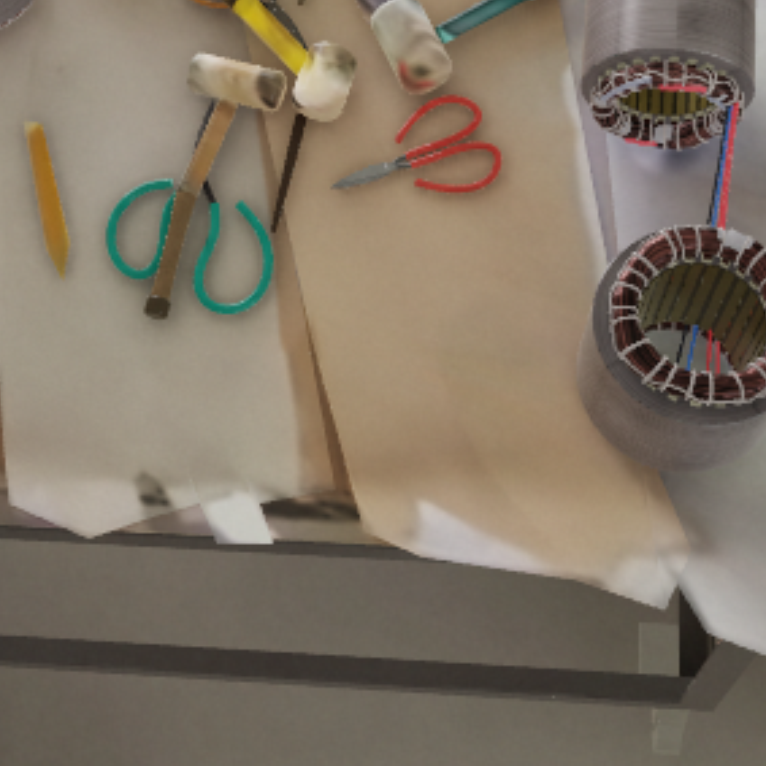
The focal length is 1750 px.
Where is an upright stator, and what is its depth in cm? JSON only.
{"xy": [640, 426], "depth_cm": 133.1}
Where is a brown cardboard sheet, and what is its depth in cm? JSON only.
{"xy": [488, 355], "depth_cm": 148.2}
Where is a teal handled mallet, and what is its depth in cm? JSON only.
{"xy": [391, 31], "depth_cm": 158.3}
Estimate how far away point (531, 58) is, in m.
1.608
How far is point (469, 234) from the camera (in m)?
1.535
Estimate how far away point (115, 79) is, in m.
1.645
